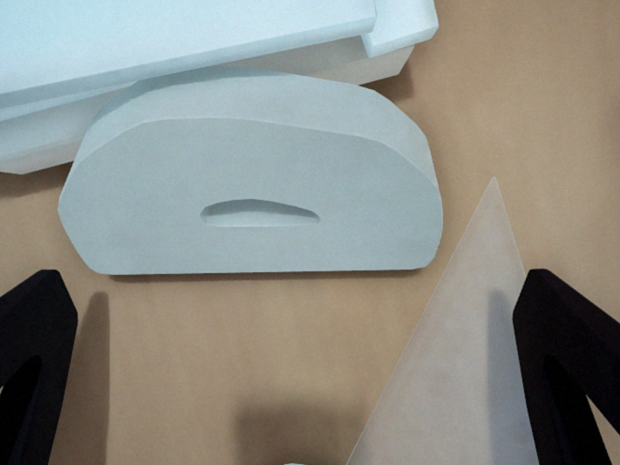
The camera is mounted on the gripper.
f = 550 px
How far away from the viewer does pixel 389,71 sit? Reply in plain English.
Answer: 118 millimeters or so.
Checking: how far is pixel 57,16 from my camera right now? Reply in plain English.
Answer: 83 millimeters.
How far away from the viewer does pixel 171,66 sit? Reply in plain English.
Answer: The camera is 87 millimeters from pixel 171,66.
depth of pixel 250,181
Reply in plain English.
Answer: 95 millimeters from the camera.
